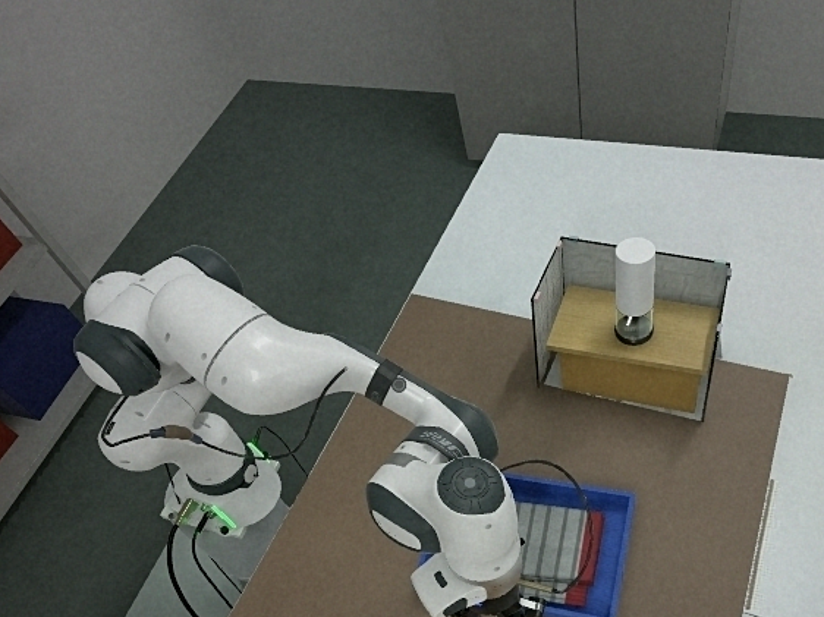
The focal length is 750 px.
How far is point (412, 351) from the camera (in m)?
1.504
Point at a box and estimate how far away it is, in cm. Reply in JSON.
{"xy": [609, 589], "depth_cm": 117.5}
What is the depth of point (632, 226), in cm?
162.0
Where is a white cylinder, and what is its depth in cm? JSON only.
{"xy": [628, 293], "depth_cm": 117.1}
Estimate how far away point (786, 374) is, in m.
1.357
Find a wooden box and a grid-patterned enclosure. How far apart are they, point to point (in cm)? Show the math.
Wooden box: at (598, 372), depth ≈ 132.2 cm
Grid-patterned enclosure: at (694, 293), depth ≈ 129.3 cm
Offset across the image ≈ 20.9 cm
Depth offset = 132.2 − 129.3 = 2.9 cm
Straight-line distance = √(offset across the image² + depth offset²) = √(20.9² + 2.9²) = 21.1 cm
